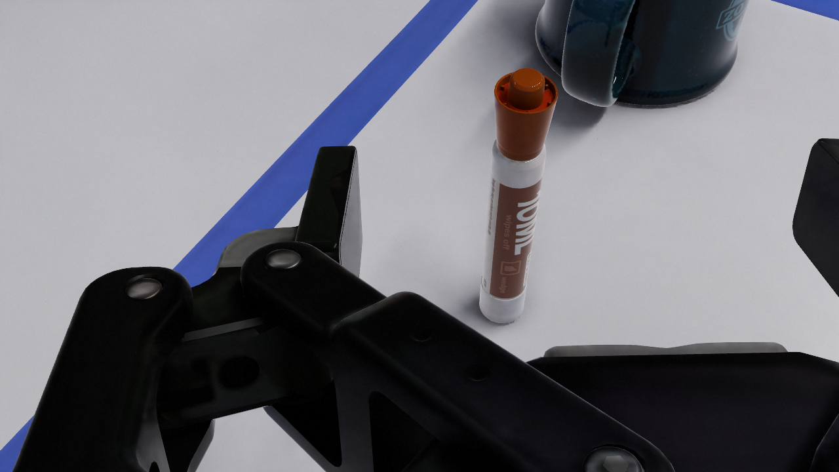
tool-frame planar TCP move to the point at (599,172) - 5 cm to the right, 10 cm down.
measured fingertip distance to the marker located at (510,272) - 13 cm.
the point at (421,80) side relative to gripper (left/right) - Left.
side offset from the jaws to the point at (0,170) - 23 cm to the left.
gripper line to the point at (0,170), vertical (wrist cam) - 10 cm down.
